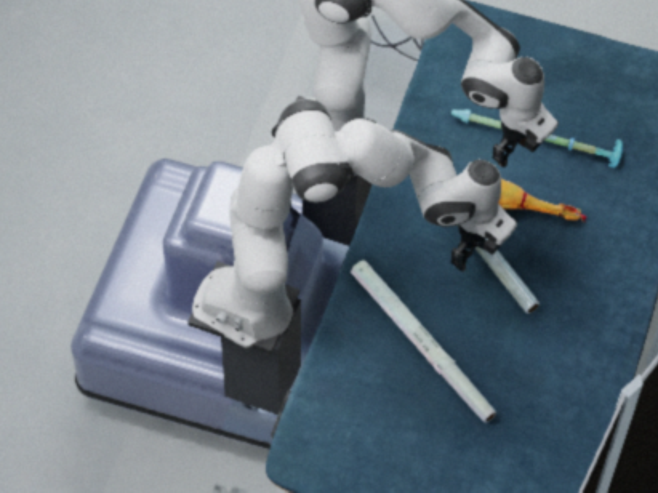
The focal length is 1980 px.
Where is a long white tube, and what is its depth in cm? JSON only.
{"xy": [458, 378], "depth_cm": 439.4}
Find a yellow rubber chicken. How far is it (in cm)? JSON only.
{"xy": [509, 196], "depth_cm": 464.0}
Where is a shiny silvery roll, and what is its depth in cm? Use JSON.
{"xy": [516, 292], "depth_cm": 452.7}
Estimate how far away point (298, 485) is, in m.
4.269
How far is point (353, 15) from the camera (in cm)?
411.4
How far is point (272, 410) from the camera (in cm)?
471.4
